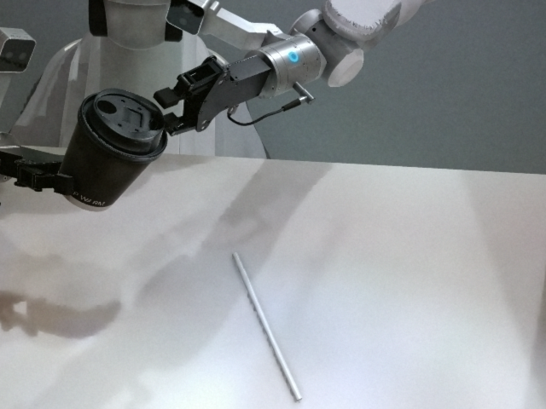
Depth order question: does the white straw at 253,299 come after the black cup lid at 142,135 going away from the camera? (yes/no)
yes
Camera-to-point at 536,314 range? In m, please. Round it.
1.03
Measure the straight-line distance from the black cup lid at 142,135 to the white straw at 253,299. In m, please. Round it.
0.34
